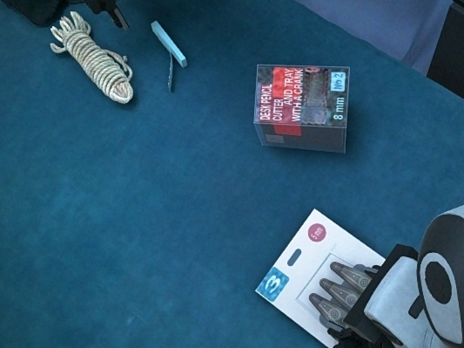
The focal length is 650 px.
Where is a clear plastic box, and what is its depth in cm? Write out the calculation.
Position in the image: (311, 109)
Opposite edges: (255, 104), (347, 109)
Apparent span = sqrt((347 - 255)**2 + (109 - 104)**2) = 92 px
True span ~ 11.3 cm
Distance = focal length * true span / apparent span = 650 * 11.3 / 92 = 79.8 cm
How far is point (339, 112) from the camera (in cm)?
79.0
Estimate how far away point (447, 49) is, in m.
1.01
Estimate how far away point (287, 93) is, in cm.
80.4
